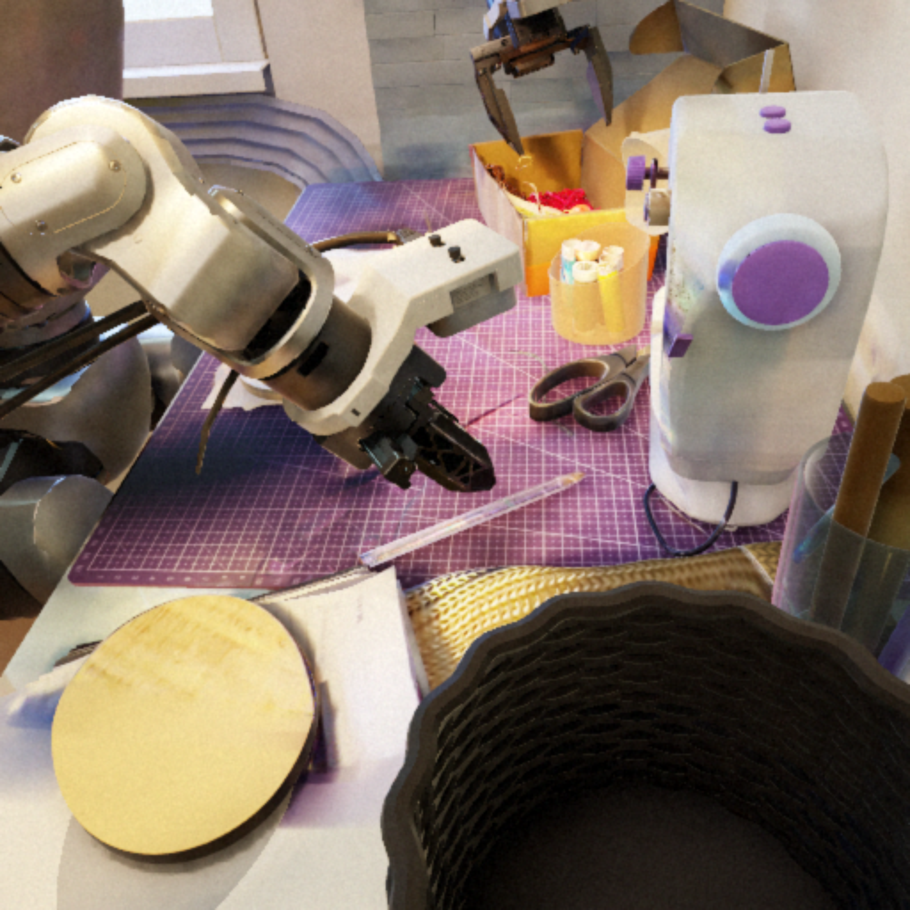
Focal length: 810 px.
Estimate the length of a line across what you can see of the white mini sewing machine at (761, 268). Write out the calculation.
Physical size: about 21.5 cm
Edges: (752, 94), (776, 516)
Size in pixels = sqrt((776 - 752)^2 + (516 - 94)^2) = 423 px
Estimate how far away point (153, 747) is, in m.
0.332
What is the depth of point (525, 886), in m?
0.297
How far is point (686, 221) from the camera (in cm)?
37.4
